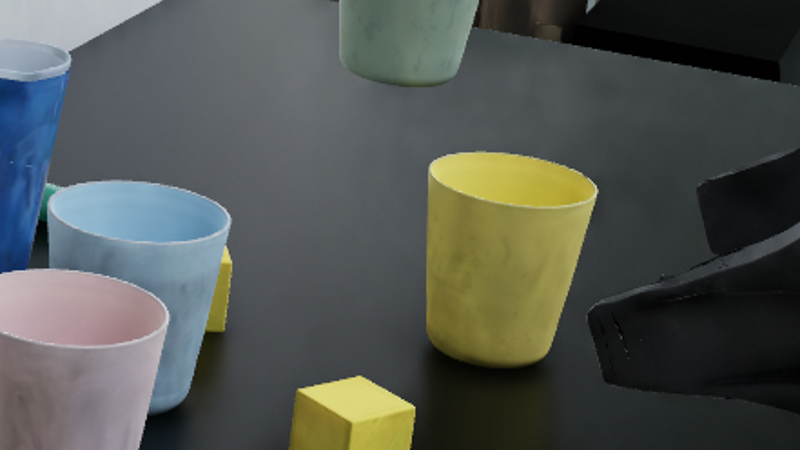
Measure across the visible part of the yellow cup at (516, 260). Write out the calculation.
Physical span ≈ 6.7 cm
Opposite edges: (426, 258), (576, 262)
Span in pixels = sqrt((576 - 426)^2 + (262 - 258)^2) = 150 px
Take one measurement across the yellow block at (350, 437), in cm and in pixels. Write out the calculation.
Physical span ≈ 4.7 cm
Opposite edges: (292, 429), (409, 446)
Span in pixels = sqrt((409 - 292)^2 + (446 - 429)^2) = 118 px
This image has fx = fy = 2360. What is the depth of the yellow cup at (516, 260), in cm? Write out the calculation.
Depth = focal length * physical span / span in pixels = 2360 * 6.7 / 150 = 105.4 cm
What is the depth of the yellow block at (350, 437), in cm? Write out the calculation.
Depth = focal length * physical span / span in pixels = 2360 * 4.7 / 118 = 94.0 cm
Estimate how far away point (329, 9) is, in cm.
167.1
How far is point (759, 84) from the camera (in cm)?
158.4
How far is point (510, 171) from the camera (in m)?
1.10
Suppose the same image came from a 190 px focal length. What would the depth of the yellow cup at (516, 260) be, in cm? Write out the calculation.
Depth = focal length * physical span / span in pixels = 190 * 6.7 / 150 = 8.5 cm
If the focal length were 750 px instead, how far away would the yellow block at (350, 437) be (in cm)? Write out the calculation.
Depth = focal length * physical span / span in pixels = 750 * 4.7 / 118 = 29.9 cm
